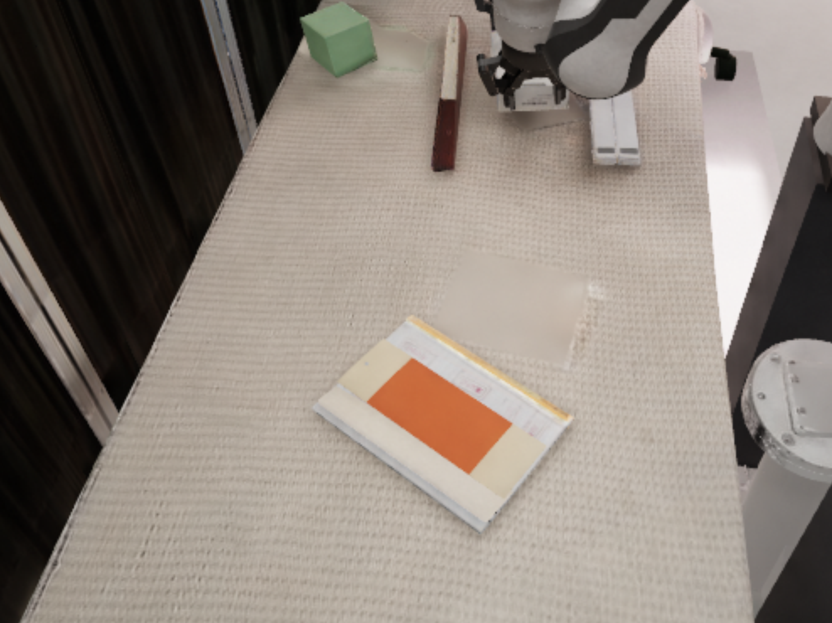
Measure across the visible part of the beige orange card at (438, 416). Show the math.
True size ≈ 6.7 cm
Opposite edges: (421, 442), (459, 388)
Size in pixels = √((459 − 421)² + (442 − 388)²) = 66 px
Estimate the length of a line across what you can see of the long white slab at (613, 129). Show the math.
True size ≈ 6.1 cm
Opposite edges: (591, 132), (636, 127)
Size in pixels = √((636 − 591)² + (132 − 127)²) = 45 px
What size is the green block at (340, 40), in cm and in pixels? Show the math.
True size ≈ 9.5 cm
Opposite edges: (327, 6), (352, 70)
Size in pixels = √((352 − 327)² + (70 − 6)²) = 69 px
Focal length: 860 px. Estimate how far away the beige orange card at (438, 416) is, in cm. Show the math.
Depth = focal length × true size ÷ size in pixels = 860 × 6.7 ÷ 66 = 87.3 cm
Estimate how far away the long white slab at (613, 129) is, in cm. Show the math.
Depth = focal length × true size ÷ size in pixels = 860 × 6.1 ÷ 45 = 116.6 cm
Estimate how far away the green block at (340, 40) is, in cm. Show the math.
Depth = focal length × true size ÷ size in pixels = 860 × 9.5 ÷ 69 = 118.4 cm
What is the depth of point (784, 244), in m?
1.236
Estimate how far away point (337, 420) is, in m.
0.820
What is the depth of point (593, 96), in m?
0.827
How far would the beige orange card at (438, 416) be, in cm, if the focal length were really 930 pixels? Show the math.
Depth = focal length × true size ÷ size in pixels = 930 × 6.7 ÷ 66 = 94.4 cm
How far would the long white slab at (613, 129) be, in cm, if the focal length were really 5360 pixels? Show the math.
Depth = focal length × true size ÷ size in pixels = 5360 × 6.1 ÷ 45 = 726.6 cm
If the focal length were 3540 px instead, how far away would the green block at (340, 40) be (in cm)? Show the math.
Depth = focal length × true size ÷ size in pixels = 3540 × 9.5 ÷ 69 = 487.4 cm
